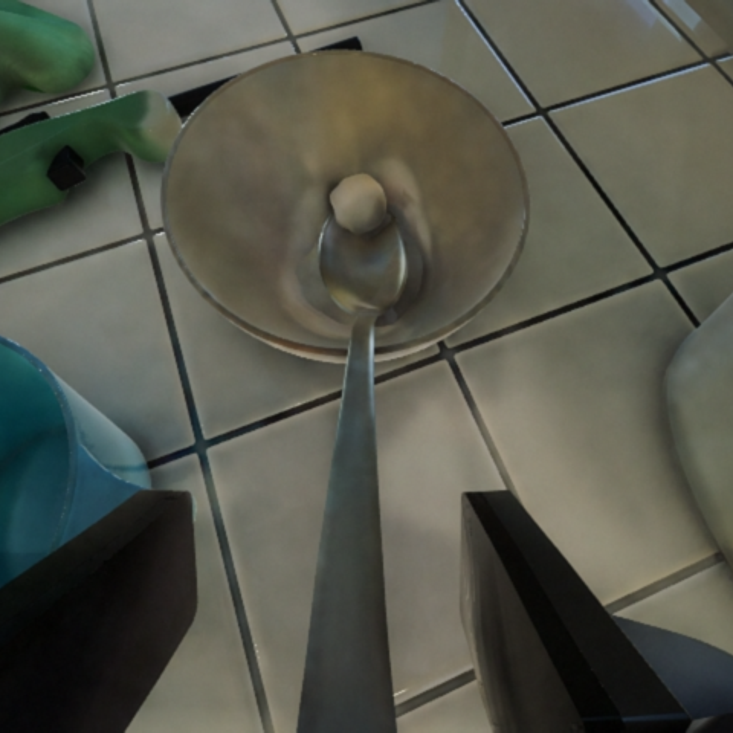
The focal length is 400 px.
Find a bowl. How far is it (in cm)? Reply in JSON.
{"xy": [348, 148], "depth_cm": 18.1}
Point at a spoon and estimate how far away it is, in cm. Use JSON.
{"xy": [345, 603], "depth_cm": 6.9}
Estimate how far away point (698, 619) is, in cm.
14.5
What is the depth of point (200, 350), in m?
0.181
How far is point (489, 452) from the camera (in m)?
0.166
